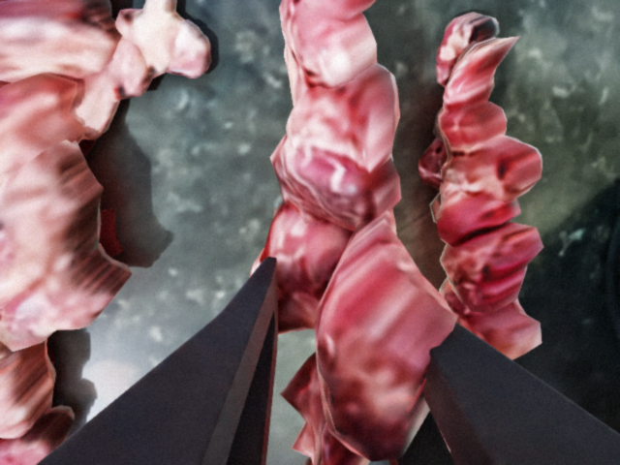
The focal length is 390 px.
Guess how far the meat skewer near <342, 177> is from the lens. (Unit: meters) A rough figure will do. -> 0.09 meters.
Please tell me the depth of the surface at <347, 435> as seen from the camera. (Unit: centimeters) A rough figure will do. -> 6 centimeters.
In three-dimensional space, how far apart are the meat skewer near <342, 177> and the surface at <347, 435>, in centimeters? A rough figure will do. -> 5 centimeters.
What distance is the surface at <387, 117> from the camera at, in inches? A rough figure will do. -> 3 inches.
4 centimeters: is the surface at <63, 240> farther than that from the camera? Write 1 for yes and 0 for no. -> 1
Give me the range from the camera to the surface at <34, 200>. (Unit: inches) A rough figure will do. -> 4 inches.
